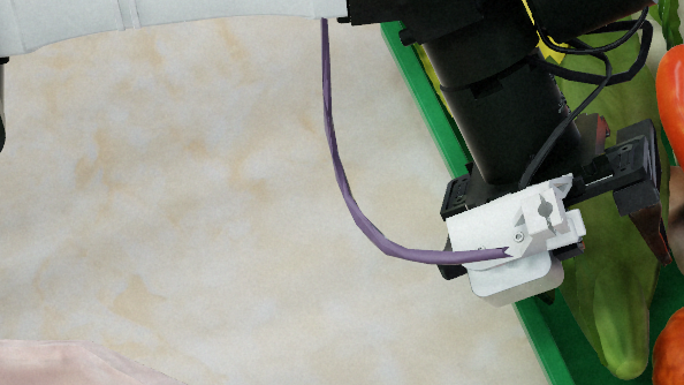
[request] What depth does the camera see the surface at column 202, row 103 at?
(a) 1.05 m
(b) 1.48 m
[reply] (b) 1.48 m
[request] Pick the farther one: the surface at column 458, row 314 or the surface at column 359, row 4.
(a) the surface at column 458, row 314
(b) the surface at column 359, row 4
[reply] (a) the surface at column 458, row 314
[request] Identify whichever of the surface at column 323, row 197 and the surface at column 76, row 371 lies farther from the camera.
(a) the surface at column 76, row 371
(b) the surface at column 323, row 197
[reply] (b) the surface at column 323, row 197
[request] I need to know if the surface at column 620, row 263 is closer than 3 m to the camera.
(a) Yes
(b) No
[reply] (a) Yes
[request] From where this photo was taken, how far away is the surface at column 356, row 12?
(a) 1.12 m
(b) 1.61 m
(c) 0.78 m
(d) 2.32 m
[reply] (a) 1.12 m
